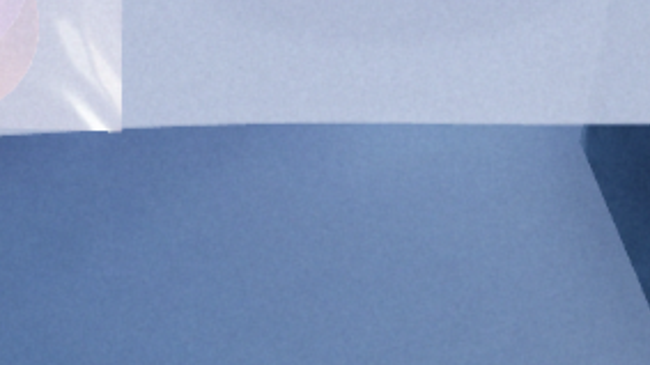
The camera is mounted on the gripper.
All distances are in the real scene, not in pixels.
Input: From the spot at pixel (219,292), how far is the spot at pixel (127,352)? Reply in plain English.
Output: Close to 10 mm.
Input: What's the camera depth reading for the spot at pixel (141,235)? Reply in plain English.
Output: Roughly 108 mm from the viewpoint.
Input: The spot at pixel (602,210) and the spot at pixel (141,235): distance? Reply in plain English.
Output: It's about 41 mm.
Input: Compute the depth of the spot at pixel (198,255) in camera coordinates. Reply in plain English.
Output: That's 109 mm.
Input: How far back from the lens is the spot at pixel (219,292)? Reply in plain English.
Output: I'd estimate 109 mm.
